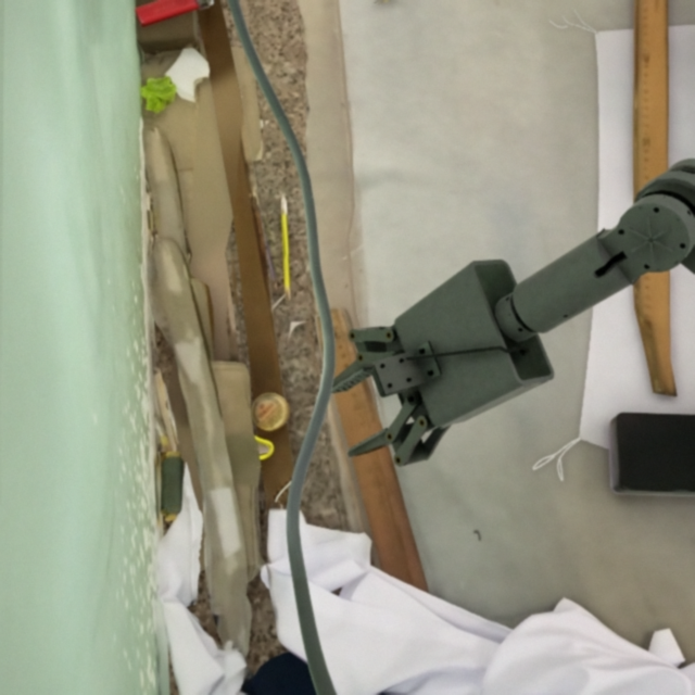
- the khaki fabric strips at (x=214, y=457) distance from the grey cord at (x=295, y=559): 38.5 cm
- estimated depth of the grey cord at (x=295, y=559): 49.1 cm
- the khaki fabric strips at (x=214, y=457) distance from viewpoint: 86.3 cm
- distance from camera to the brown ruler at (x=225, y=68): 101.1 cm
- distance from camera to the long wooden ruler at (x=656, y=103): 99.2 cm
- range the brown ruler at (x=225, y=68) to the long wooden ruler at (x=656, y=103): 46.5 cm
